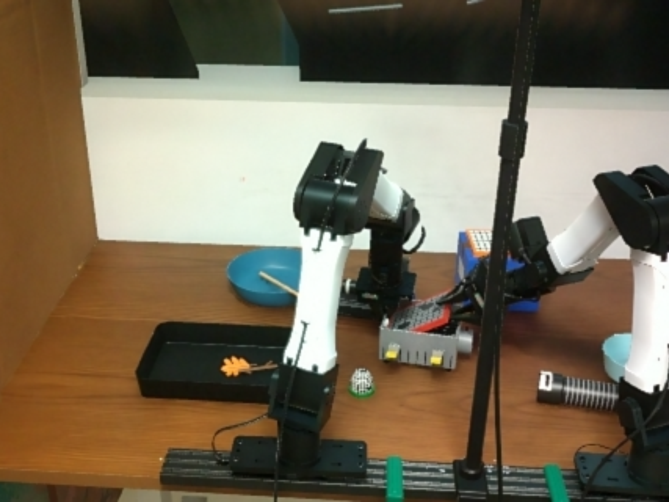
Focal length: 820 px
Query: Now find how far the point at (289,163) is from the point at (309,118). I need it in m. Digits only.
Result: 0.12
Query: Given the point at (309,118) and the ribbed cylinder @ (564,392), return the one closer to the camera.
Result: ribbed cylinder @ (564,392)
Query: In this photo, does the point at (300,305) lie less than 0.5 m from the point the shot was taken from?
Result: No.
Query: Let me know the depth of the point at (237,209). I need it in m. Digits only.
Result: 1.88
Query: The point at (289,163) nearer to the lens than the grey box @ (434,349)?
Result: No.
